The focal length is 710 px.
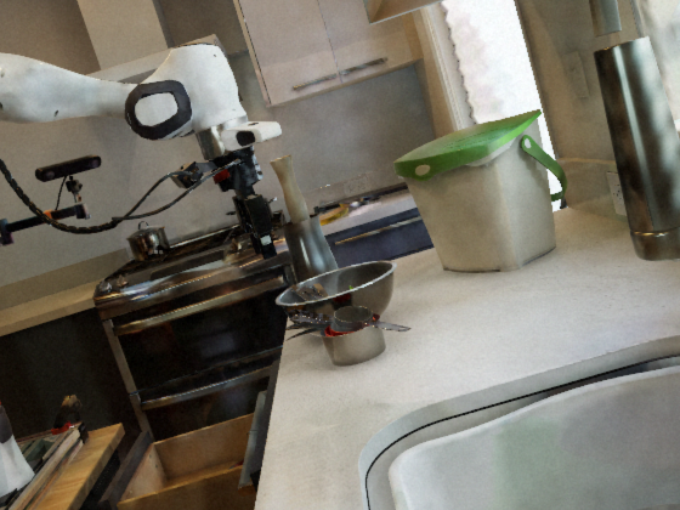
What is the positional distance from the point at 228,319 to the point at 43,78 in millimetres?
1610

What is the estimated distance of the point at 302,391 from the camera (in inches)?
35.66

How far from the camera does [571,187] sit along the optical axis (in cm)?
149.9

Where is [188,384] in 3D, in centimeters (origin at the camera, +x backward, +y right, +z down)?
(-265.2, -56.7, 48.5)

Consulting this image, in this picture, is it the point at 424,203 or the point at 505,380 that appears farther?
the point at 424,203

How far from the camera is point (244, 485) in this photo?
0.86 metres

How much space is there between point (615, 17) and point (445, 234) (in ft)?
2.95

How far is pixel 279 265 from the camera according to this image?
2622mm

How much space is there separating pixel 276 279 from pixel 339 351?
5.402ft

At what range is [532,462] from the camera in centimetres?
73.5

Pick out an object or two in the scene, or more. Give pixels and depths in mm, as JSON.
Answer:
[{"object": "small measuring cup", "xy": [363, 318], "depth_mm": 992}, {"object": "white bin", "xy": [463, 199], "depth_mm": 1177}, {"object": "oven door", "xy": [173, 347], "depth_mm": 2627}]

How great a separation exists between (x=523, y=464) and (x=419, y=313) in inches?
15.19

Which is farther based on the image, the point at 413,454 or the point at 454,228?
the point at 454,228

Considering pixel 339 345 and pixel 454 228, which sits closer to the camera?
pixel 339 345

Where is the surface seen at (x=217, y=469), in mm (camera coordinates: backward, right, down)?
(-1527, -263, 461)

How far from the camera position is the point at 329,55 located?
9.434ft

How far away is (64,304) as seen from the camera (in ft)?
8.89

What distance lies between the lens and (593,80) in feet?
4.16
